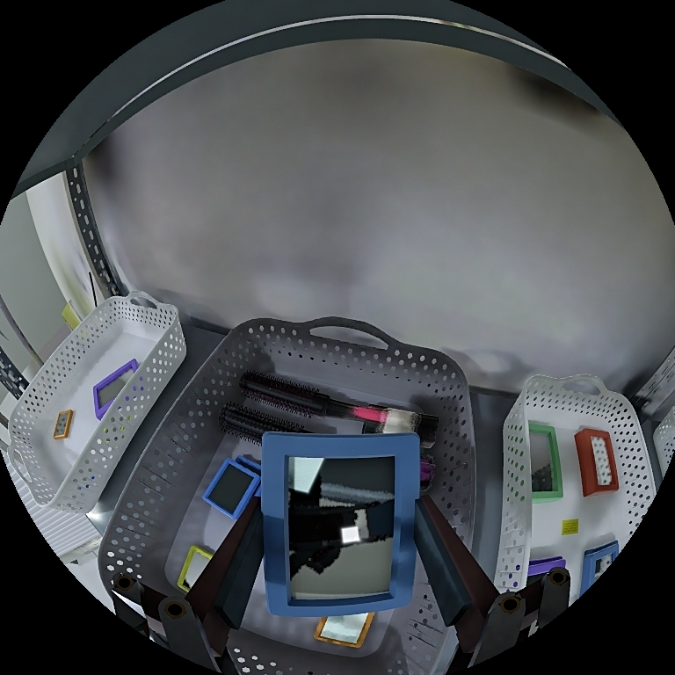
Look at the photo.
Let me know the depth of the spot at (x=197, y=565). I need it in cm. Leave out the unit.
12.7
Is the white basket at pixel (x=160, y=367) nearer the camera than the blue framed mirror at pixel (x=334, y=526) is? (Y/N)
N
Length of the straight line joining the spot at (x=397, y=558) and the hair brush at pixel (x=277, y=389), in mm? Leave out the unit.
211
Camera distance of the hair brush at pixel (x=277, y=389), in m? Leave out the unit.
0.261
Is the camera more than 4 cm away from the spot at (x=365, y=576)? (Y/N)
Y
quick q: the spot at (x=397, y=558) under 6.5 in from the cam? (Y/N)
Y
